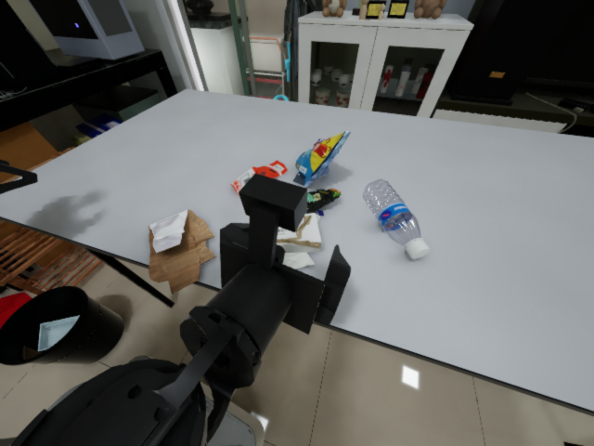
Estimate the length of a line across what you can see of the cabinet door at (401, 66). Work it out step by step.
True size ≈ 38.7 cm
Edges: (370, 60), (448, 77)
Size in the image = √((448 − 370)² + (77 − 60)²) = 80 px
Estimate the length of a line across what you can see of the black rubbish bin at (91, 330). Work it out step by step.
True size ≈ 29.1 cm
Edges: (61, 286), (62, 364)
Size in the image = √((62 − 61)² + (364 − 286)²) = 78 px
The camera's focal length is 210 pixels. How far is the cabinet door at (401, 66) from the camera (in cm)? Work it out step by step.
Depth = focal length × true size / size in the image = 210 × 38.7 / 80 = 101.6 cm
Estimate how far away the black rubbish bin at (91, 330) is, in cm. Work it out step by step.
Depth = focal length × true size / size in the image = 210 × 29.1 / 78 = 78.3 cm
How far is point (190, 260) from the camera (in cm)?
35.3
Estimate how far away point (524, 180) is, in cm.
50.0
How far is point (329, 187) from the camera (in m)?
0.486
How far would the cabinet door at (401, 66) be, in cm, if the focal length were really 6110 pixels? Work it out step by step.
Depth = focal length × true size / size in the image = 6110 × 38.7 / 80 = 2955.7 cm
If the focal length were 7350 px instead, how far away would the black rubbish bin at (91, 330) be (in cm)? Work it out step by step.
Depth = focal length × true size / size in the image = 7350 × 29.1 / 78 = 2742.1 cm
